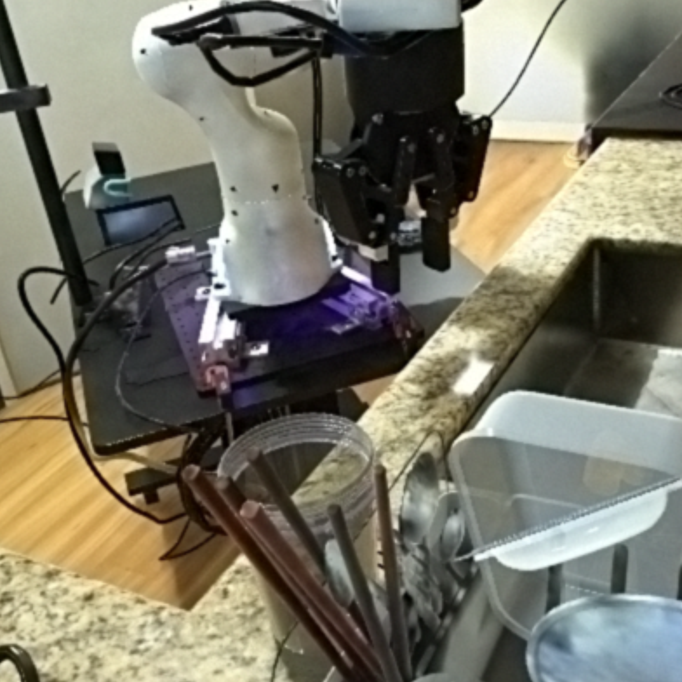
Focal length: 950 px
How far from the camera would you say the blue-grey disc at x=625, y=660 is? About 43.9 centimeters
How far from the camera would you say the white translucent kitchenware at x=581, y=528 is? About 41.0 centimeters
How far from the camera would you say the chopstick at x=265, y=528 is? About 35.7 centimeters
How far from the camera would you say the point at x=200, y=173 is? About 199.8 centimeters
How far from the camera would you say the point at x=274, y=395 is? About 118.9 centimeters
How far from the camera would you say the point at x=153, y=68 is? About 109.8 centimeters
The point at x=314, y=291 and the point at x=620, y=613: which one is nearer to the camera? The point at x=620, y=613
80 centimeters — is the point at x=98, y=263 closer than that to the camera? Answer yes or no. No
